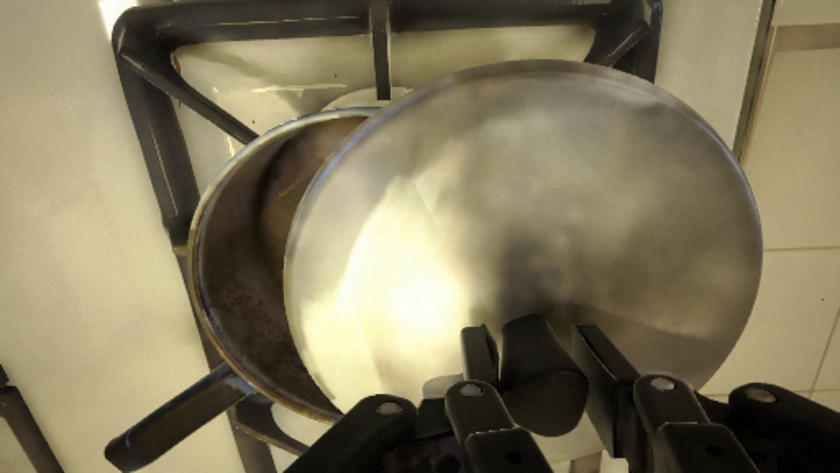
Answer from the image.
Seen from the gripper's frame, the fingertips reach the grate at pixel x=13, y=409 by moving 31.2 centimeters left, 12.7 centimeters down and 17.9 centimeters forward.
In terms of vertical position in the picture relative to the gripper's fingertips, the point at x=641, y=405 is further down.
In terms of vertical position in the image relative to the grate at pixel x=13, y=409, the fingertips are further up.
